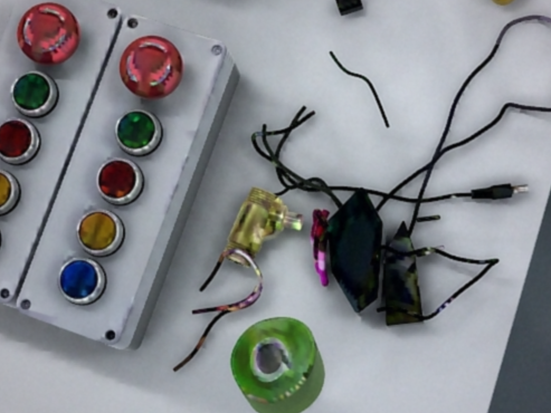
Question: Depth of the spot at pixel column 176, row 274 from the viewer?
[A] 0.54 meters [B] 1.03 meters
Answer: B

Question: what depth is the grey button box seen at column 98, row 237 at
[A] 2.10 meters [B] 0.97 meters
Answer: B

Question: How far from the camera would you say the green roll seen at column 275, row 382 is?
[A] 0.48 meters [B] 1.85 meters [C] 0.94 meters [D] 0.25 meters
Answer: C

Question: distance from the spot at pixel column 176, row 274 to the spot at pixel column 325, row 79?
[A] 0.04 meters [B] 0.16 meters [C] 0.08 meters [D] 0.35 meters
Answer: B

